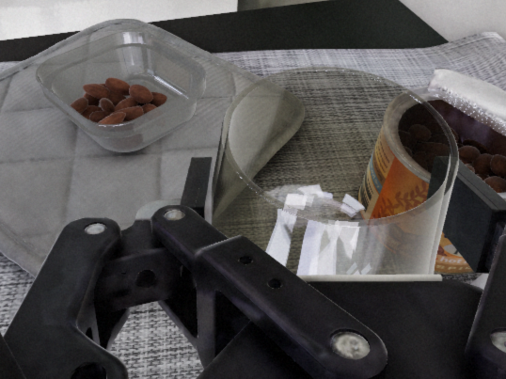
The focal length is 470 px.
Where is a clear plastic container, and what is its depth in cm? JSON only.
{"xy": [170, 80], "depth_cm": 33.3}
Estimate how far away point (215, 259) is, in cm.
9.4
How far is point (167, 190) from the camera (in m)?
0.27
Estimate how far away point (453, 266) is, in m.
0.24
